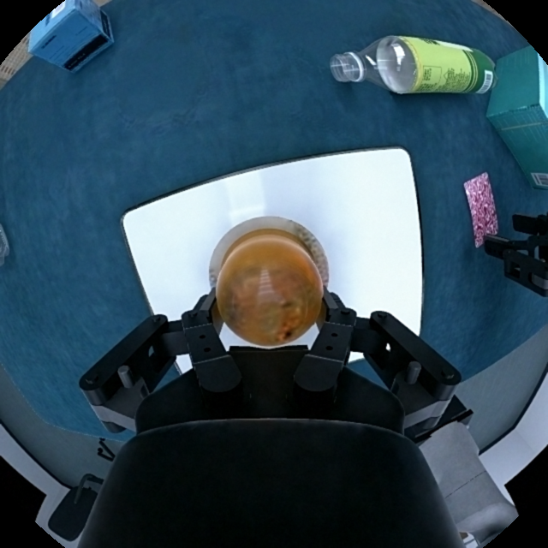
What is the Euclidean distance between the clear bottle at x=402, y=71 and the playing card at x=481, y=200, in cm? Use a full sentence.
The straight-line distance between the clear bottle at x=402, y=71 and the playing card at x=481, y=200 is 18.8 cm.
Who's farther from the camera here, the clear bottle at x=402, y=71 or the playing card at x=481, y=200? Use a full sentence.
Of the pair the clear bottle at x=402, y=71 and the playing card at x=481, y=200, the one farther out is the playing card.
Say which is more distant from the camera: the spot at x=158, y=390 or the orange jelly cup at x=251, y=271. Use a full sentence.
Comparing the orange jelly cup at x=251, y=271 and the spot at x=158, y=390, the more distant object is the orange jelly cup at x=251, y=271.
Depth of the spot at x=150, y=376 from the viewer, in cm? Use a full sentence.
From where the picture was taken, the spot at x=150, y=376 is about 8.8 cm away.
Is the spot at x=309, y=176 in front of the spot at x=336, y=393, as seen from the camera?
No.
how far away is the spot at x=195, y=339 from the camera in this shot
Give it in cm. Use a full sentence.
From where the picture was taken, the spot at x=195, y=339 is about 8.3 cm away.
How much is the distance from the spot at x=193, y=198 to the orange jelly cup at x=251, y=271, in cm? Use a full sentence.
Measured point to point, the spot at x=193, y=198 and the orange jelly cup at x=251, y=271 are 11.7 cm apart.
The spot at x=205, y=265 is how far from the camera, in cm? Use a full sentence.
The estimated depth of the spot at x=205, y=265 from the camera is 21.2 cm.
